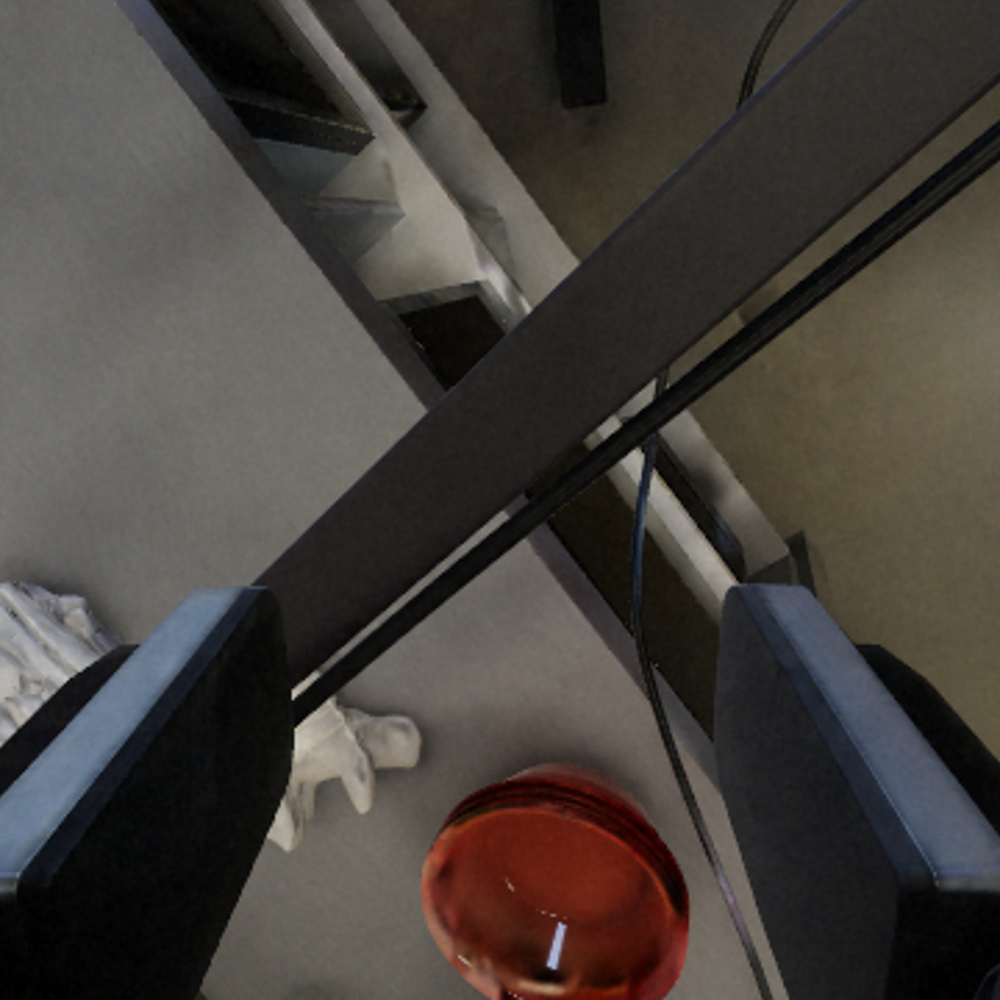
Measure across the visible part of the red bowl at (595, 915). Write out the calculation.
Physical span ≈ 15.3 cm
Edge pixels: (422, 899), (677, 899)
Span in the image = 677 − 422 = 255 px
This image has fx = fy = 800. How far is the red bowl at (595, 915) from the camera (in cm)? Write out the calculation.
Distance from the camera = focal length × physical span / span in the image = 800 × 15.3 / 255 = 48.0 cm
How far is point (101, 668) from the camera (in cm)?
6.5
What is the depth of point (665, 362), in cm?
12.2
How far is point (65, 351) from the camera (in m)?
0.52
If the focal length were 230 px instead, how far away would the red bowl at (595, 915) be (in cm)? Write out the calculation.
Distance from the camera = focal length × physical span / span in the image = 230 × 15.3 / 255 = 13.8 cm
